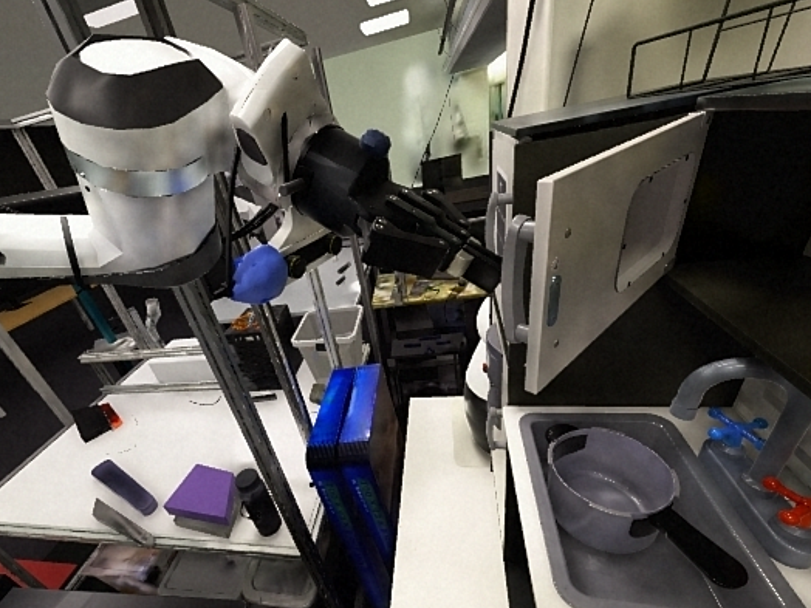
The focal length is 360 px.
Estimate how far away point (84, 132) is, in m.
0.224
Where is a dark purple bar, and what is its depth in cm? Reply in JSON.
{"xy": [109, 472], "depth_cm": 148.9}
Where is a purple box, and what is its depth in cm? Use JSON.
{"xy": [217, 491], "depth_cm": 124.6}
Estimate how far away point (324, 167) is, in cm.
26.8
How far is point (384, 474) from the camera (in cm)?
116.9
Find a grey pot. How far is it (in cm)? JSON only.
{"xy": [607, 491], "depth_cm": 47.9}
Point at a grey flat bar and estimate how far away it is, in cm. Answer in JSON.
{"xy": [110, 520], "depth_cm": 128.4}
